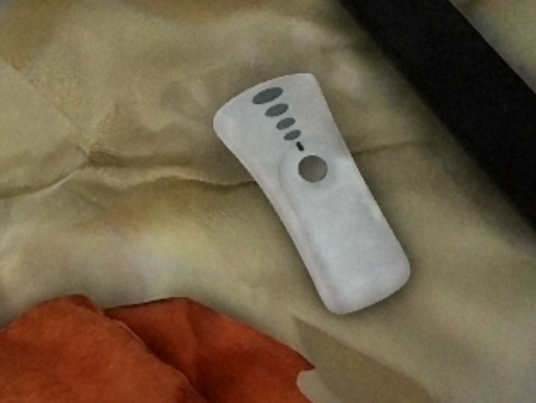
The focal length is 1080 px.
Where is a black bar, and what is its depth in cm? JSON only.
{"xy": [439, 64], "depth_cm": 59.4}
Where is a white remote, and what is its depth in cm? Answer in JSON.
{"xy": [320, 175], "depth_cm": 54.8}
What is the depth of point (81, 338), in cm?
52.7
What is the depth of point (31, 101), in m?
0.656
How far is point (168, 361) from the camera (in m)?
0.536
